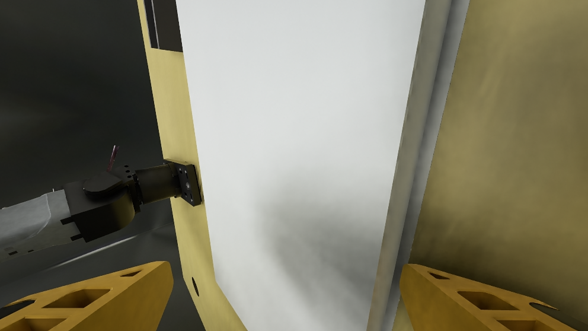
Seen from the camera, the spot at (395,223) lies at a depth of 9 cm.
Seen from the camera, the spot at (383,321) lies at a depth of 12 cm.
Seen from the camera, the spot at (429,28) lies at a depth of 6 cm.
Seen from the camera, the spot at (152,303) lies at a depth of 7 cm.
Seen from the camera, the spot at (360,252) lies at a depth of 7 cm.
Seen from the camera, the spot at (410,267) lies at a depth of 8 cm.
